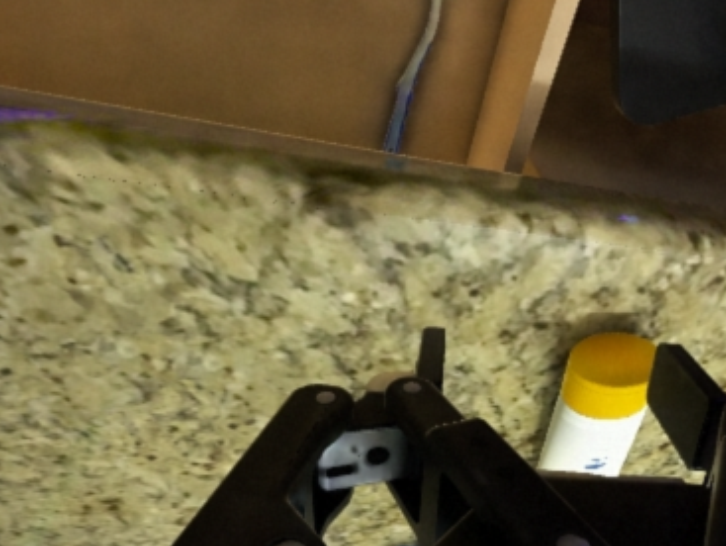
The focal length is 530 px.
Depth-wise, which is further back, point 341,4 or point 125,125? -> point 341,4
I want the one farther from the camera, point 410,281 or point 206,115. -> point 206,115
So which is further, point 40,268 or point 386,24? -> point 386,24
